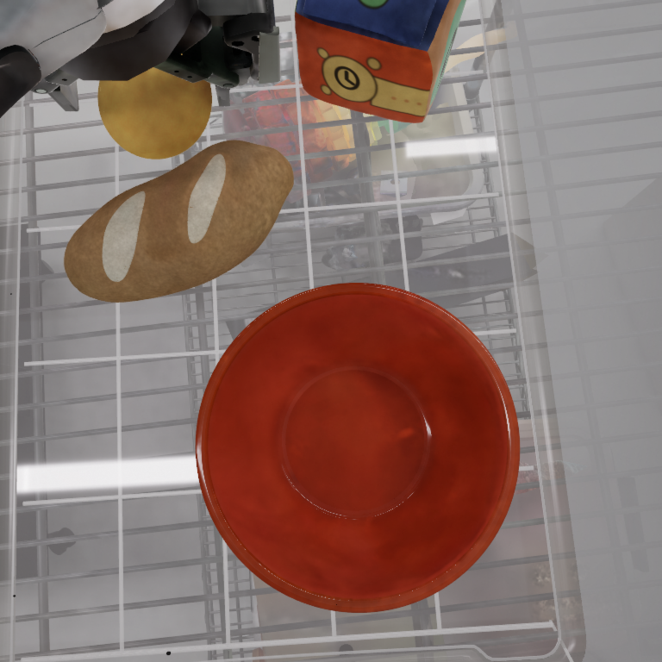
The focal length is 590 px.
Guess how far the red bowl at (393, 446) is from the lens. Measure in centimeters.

The red bowl at (393, 446) sits about 34.3 cm away.

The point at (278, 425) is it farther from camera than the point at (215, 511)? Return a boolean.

True

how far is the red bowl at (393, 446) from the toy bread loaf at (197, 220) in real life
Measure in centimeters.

I get 16.6 cm.

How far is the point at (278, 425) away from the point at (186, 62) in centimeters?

Approximately 19.5 cm.

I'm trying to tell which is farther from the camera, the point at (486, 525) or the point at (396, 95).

The point at (396, 95) is further away.

